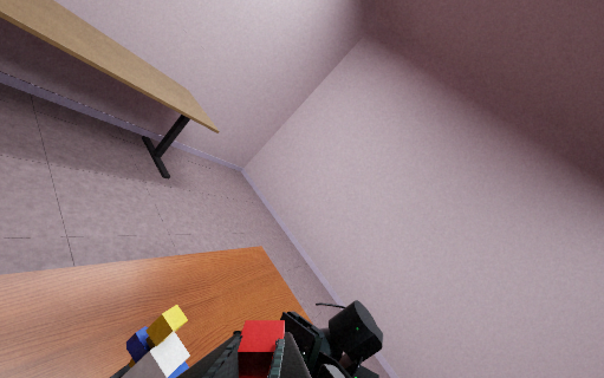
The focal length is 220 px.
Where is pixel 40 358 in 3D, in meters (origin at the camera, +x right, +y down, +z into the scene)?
(-0.433, 0.280, 0.335)

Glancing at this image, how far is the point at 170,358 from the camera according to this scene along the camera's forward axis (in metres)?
0.167

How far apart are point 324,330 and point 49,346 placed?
47.3 centimetres

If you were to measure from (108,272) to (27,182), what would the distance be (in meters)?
1.333

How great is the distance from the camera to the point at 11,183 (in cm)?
114.3

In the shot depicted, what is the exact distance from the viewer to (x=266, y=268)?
1014mm

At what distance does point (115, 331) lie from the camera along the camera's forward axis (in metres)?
0.432

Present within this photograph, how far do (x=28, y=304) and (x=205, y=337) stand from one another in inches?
13.95

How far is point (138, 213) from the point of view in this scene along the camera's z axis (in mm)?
1632

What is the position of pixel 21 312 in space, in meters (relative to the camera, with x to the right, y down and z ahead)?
(-0.491, 0.216, 0.357)

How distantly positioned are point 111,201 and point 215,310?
1.443 metres

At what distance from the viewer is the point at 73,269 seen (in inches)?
18.01

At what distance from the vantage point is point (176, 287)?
607 millimetres

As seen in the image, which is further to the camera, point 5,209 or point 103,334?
point 5,209

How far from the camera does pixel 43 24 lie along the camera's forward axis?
3.758ft

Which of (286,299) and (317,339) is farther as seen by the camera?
(286,299)

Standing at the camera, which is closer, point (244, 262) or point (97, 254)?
point (244, 262)
